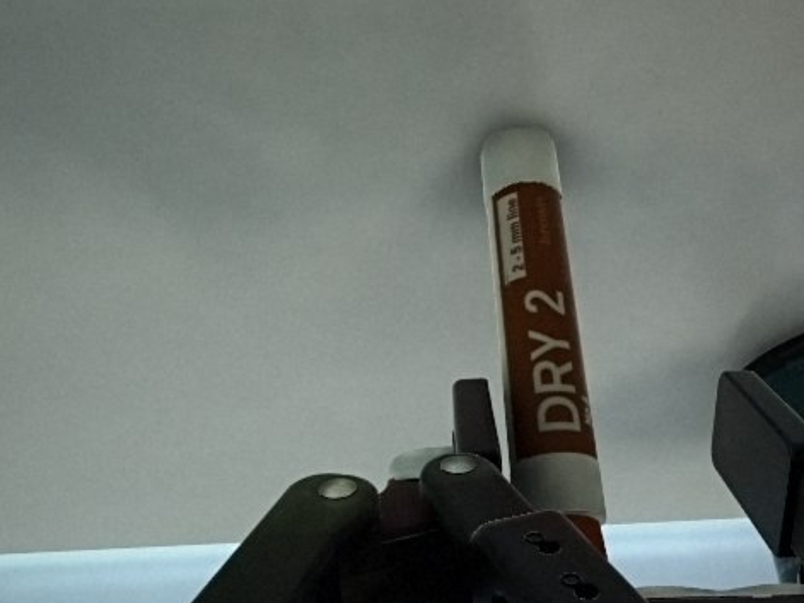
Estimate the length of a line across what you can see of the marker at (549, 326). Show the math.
True size ≈ 1.6 cm
Opposite edges: (498, 334), (578, 322)
Size in the image = √((578 − 498)² + (334 − 322)²) = 81 px
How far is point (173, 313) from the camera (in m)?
0.25
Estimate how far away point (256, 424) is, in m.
0.32
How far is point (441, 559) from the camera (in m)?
0.12
